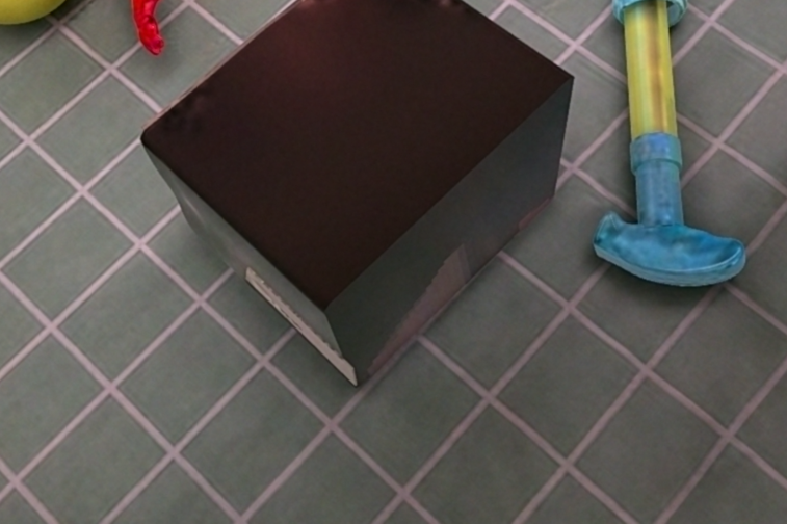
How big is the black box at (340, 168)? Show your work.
Physical size: about 13.7 cm
Endpoints: (235, 271), (493, 21)
Size in pixels = sqrt((493 - 235)^2 + (271 - 21)^2) = 359 px
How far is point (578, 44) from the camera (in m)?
0.544
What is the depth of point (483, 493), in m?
0.454
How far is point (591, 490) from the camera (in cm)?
45.2
